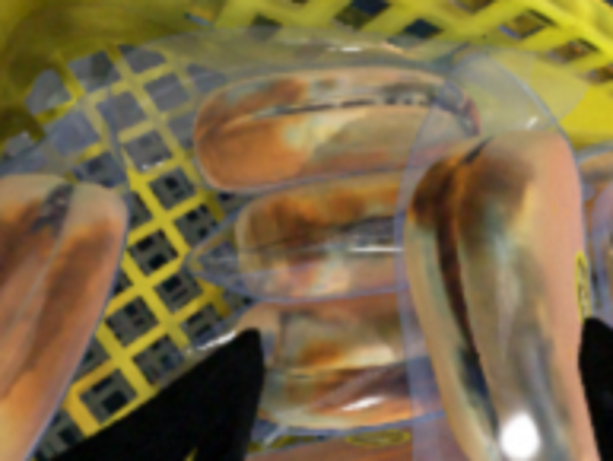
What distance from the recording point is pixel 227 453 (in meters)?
0.109

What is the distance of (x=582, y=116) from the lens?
220mm

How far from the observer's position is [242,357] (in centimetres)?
11.1

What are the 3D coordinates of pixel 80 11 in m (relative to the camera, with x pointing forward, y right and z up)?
(0.224, -0.093, 0.101)

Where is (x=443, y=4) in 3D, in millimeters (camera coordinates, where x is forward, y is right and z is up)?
(153, 51, 84)

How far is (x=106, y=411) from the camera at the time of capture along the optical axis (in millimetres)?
498

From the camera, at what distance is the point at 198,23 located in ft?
0.732

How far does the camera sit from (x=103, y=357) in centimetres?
37.0

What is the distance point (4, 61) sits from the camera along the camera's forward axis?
21.9 centimetres

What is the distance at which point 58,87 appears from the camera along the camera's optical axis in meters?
0.345

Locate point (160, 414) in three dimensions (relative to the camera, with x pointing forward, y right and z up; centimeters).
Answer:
(8.8, -1.9, -2.5)

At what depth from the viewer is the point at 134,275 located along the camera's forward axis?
0.240 meters
